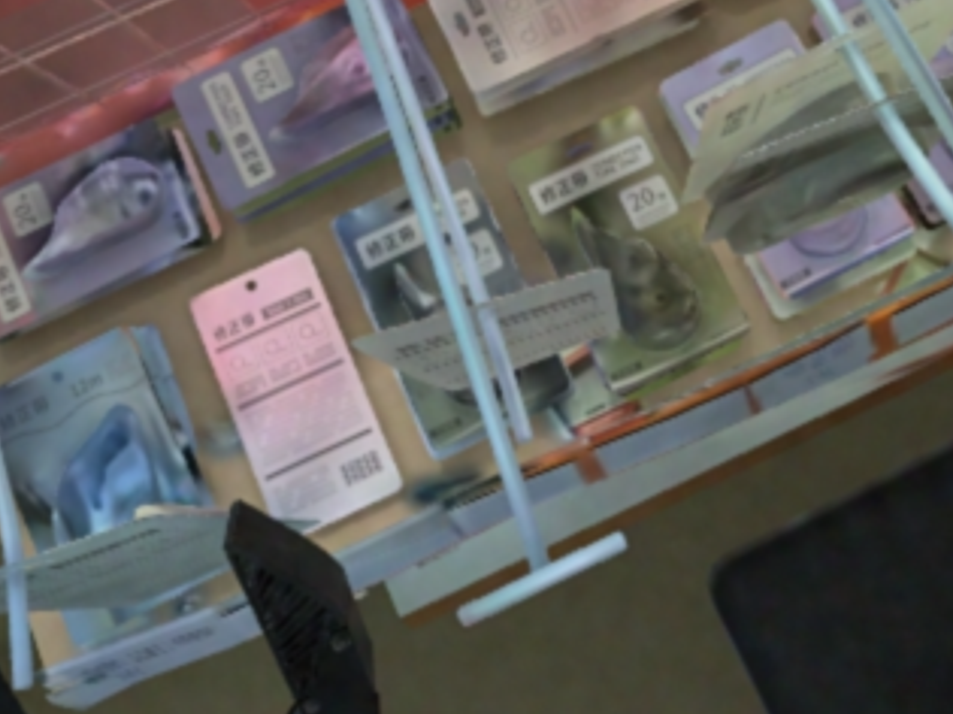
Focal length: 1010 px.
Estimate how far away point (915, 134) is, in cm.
34.4
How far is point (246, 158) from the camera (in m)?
0.604
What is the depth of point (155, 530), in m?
0.299
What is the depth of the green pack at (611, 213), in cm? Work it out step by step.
Actual size ~ 14.9 cm
Opposite edges: (573, 133), (683, 362)
Size in pixels = sqrt((683 - 573)**2 + (362 - 133)**2) = 254 px
Depth = focal length * actual size / size in pixels = 1010 * 14.9 / 254 = 59.2 cm
